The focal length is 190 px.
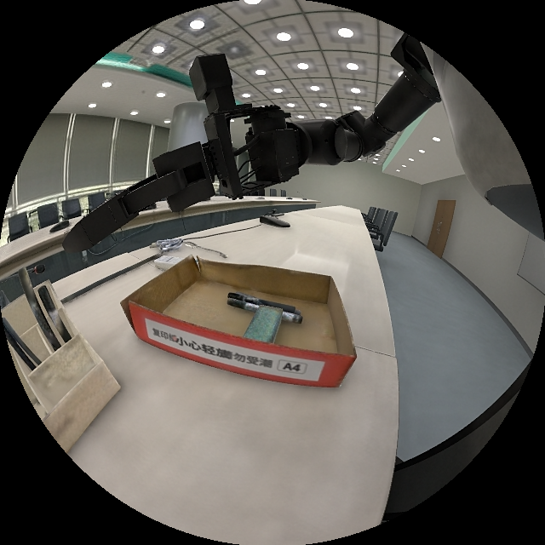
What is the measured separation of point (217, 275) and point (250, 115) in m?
0.350

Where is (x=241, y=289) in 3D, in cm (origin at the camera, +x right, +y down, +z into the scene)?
(-7.3, 3.9, 43.8)

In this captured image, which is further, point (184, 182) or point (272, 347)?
point (272, 347)

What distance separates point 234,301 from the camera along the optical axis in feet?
1.197

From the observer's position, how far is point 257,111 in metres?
0.150

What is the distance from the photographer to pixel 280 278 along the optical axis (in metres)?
0.415

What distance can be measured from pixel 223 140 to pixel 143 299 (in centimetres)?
27.8

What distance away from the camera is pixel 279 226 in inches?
44.85

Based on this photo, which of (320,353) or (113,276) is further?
(113,276)

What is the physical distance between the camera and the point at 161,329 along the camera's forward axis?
0.754 feet

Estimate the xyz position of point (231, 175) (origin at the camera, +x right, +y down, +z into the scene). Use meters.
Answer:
(-0.042, -0.099, 0.173)

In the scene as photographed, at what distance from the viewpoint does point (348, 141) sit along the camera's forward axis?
0.275 m

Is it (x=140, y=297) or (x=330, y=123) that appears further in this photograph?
(x=140, y=297)

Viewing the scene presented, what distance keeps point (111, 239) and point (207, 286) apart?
1736 millimetres

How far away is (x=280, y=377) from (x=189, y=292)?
0.914ft

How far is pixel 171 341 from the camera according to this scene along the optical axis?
0.234 metres

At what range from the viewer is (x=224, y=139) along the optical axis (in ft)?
0.486
